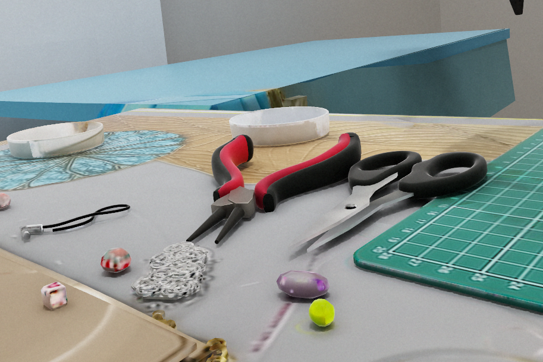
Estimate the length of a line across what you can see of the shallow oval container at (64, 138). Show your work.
Actual size ≈ 6.7 cm
Edge pixels: (9, 146), (103, 133)
Apparent size = √((103 - 9)² + (146 - 133)²) = 95 px
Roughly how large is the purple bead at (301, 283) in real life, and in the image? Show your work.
Actual size ≈ 1.6 cm
Edge pixels: (276, 281), (329, 287)
Apparent size = √((329 - 276)² + (287 - 281)²) = 53 px
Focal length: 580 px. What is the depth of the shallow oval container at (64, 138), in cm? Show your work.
Depth = focal length × actual size / apparent size = 580 × 6.7 / 95 = 40.9 cm
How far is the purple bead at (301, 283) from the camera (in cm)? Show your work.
Depth = focal length × actual size / apparent size = 580 × 1.6 / 53 = 17.5 cm
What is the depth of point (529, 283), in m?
0.161
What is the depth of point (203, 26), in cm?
155.0
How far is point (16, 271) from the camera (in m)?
0.195
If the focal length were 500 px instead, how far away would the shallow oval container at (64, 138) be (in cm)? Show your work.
Depth = focal length × actual size / apparent size = 500 × 6.7 / 95 = 35.3 cm
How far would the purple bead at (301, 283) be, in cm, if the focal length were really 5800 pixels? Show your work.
Depth = focal length × actual size / apparent size = 5800 × 1.6 / 53 = 175.1 cm
